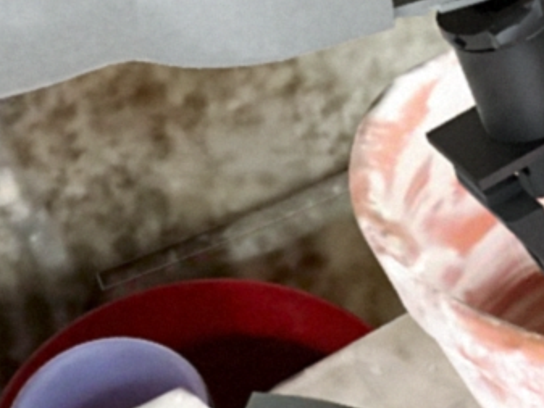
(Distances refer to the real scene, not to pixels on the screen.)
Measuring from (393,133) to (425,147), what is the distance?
3.0 centimetres

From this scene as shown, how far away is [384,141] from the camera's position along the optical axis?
140.7 centimetres

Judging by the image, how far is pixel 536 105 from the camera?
1297 mm

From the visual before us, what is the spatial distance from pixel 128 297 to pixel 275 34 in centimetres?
85.2

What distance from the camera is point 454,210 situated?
1463mm

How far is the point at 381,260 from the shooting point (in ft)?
4.351

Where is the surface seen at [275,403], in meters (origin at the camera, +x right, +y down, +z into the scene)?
(0.002, 0.113, 1.522)

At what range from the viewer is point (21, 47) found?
1.215 m

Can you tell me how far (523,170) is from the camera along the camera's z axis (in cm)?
131.4

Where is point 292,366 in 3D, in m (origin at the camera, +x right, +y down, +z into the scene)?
(0.016, 0.127, 2.094)

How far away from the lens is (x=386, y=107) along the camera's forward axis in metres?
1.407

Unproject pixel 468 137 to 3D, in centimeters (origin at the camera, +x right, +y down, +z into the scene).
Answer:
(9.7, -3.3, 133.2)

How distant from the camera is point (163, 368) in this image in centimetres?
194.8

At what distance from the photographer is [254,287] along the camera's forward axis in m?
2.068

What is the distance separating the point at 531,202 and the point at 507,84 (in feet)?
0.209
